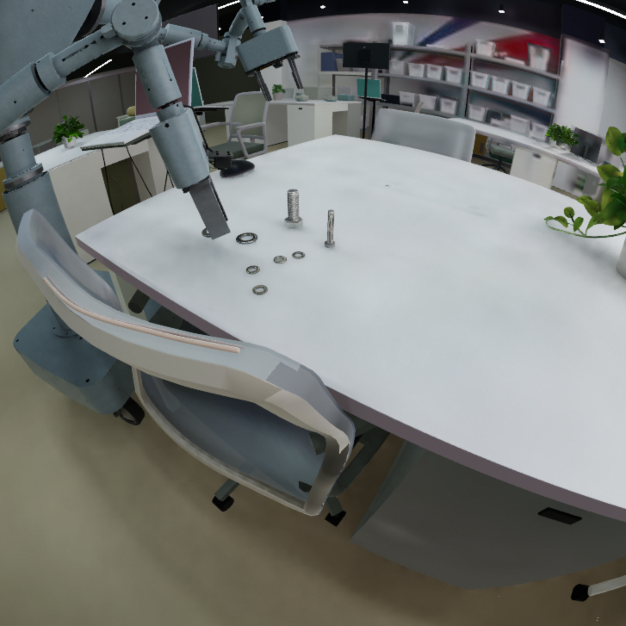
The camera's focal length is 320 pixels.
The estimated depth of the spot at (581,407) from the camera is 250 millimeters.
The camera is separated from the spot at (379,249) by 480 millimeters.
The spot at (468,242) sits 512 millimeters from the camera.
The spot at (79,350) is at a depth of 784 millimeters.
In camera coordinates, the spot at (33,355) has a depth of 748 millimeters.
